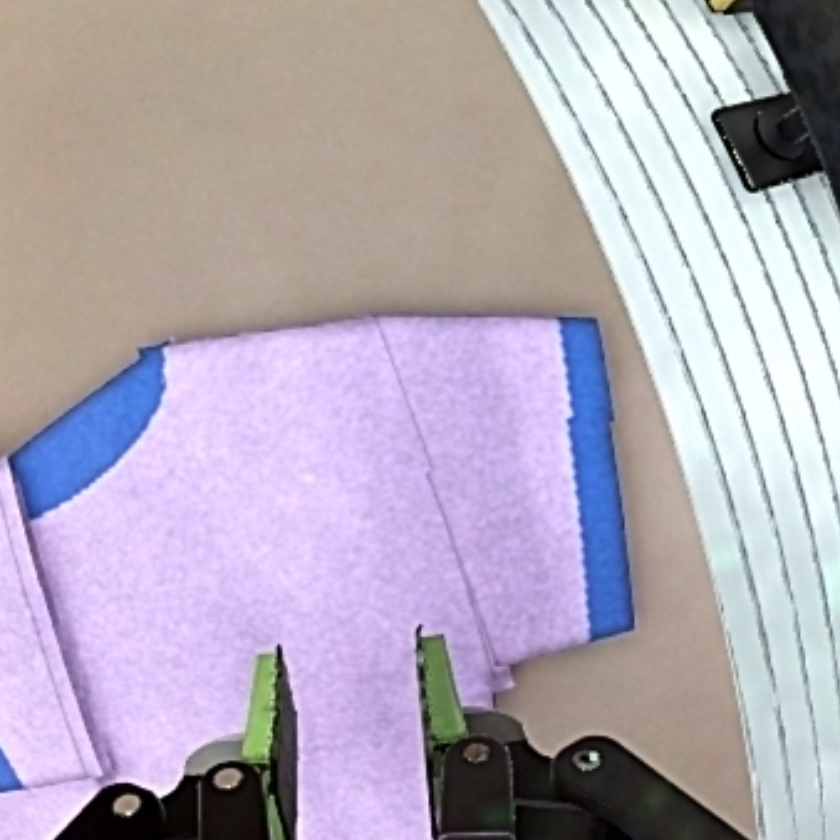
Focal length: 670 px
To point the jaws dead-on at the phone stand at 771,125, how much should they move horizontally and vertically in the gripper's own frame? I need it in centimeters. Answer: 26.4 centimeters to the right, then 19.2 centimeters up
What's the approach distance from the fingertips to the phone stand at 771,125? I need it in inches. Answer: 9.2 inches
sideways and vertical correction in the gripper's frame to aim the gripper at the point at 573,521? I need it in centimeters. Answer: 7.5 centimeters to the right, then 1.0 centimeters up
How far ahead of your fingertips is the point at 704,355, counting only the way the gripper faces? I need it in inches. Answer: 8.4 inches
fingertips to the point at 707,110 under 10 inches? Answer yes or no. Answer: No
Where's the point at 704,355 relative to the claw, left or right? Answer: Right
